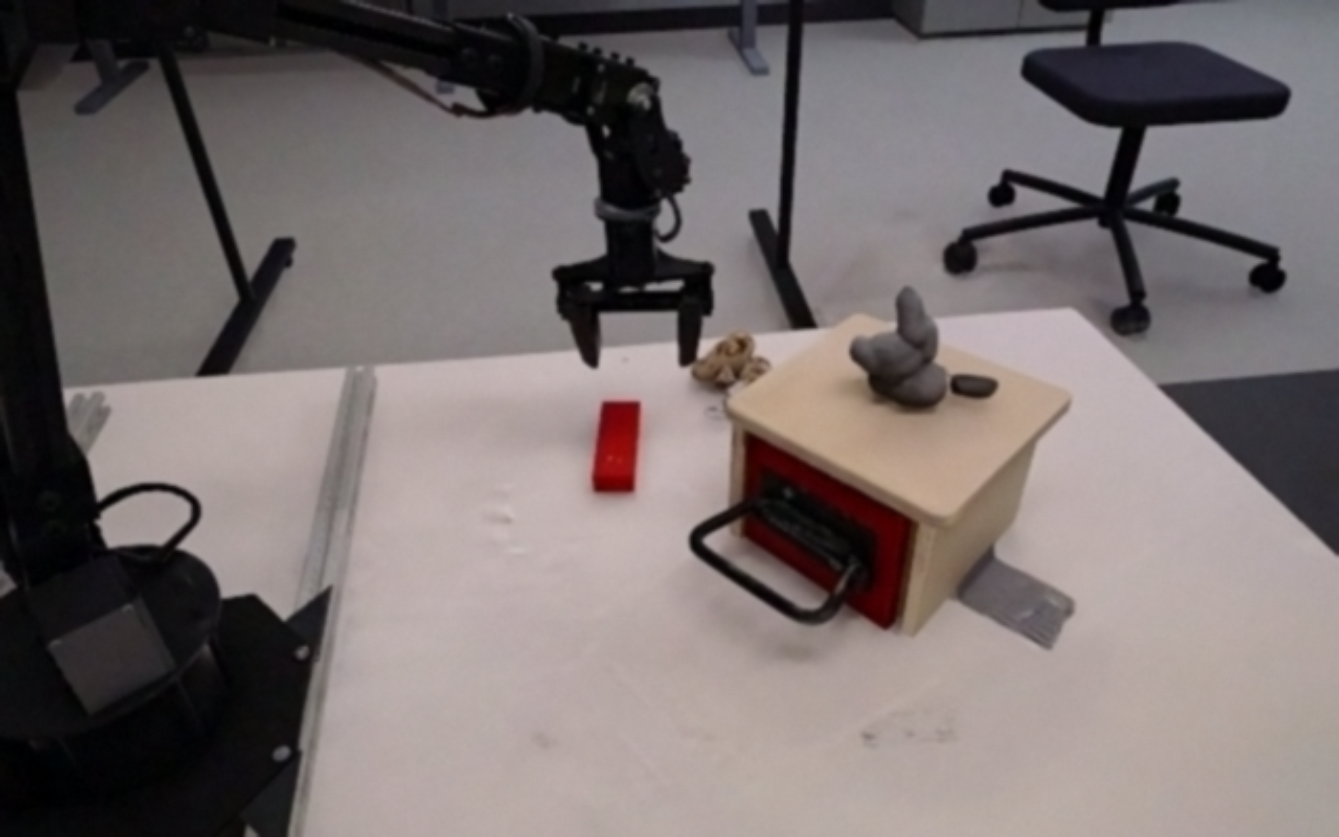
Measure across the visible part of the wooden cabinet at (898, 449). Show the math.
Actual size: about 17.9 cm
Edge pixels: (780, 364), (1008, 528)
Apparent size = sqrt((1008 - 780)^2 + (528 - 364)^2) = 281 px
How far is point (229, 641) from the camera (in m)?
0.516
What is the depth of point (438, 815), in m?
0.456
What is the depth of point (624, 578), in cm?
58.2
